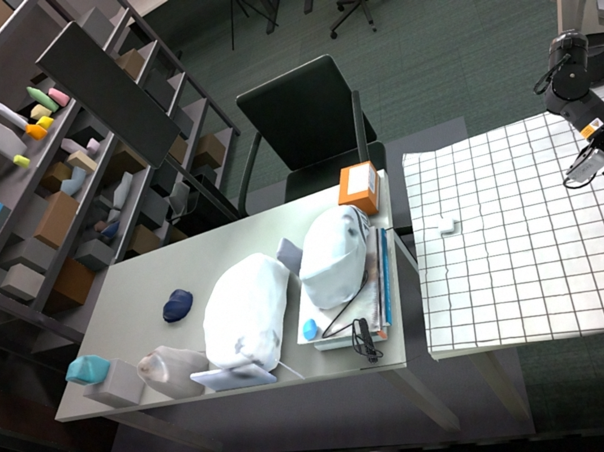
* **measured depth of the dark blue pouch @ (181, 308):** 1.47m.
* **line length the black office chair @ (306, 95) to the orange cardboard box @ (359, 183):** 0.65m.
* **depth diff the black office chair @ (306, 95) - the orange cardboard box @ (359, 183):** 0.50m.
* **the bulging bag @ (327, 265) depth estimate:** 1.04m.
* **range to the white bag @ (256, 318):** 1.11m.
* **pixel (488, 379) depth:** 1.22m.
* **camera proximity pixel (257, 275) vs pixel (592, 165):** Pixel (592, 165).
* **3D distance between pixel (488, 379) and the dark blue pouch @ (181, 308):** 0.92m.
